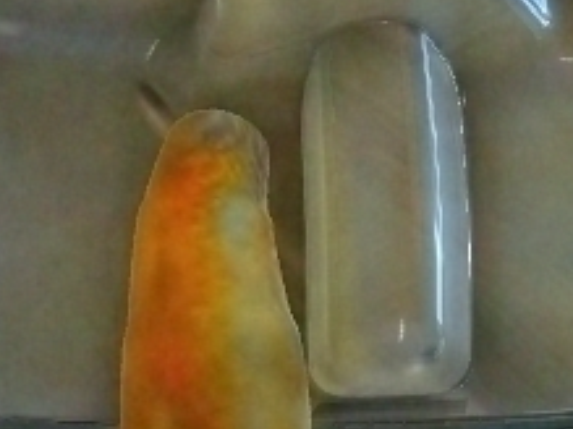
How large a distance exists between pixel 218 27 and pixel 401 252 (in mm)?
52

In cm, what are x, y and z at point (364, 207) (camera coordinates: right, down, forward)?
(1.3, -0.1, 9.4)

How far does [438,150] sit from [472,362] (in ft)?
0.138

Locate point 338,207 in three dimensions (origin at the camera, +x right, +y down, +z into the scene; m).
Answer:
(0.009, -0.001, 0.097)

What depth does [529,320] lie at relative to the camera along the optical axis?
10.6cm

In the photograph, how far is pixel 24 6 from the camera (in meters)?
0.110

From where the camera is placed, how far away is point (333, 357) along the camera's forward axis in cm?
9.9

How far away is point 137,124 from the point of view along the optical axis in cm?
12.3

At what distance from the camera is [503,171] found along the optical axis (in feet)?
0.370

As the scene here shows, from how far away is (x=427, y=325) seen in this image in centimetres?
9.1

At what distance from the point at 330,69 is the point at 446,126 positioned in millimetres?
24

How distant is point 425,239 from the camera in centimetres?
9.3

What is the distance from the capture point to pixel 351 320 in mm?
93
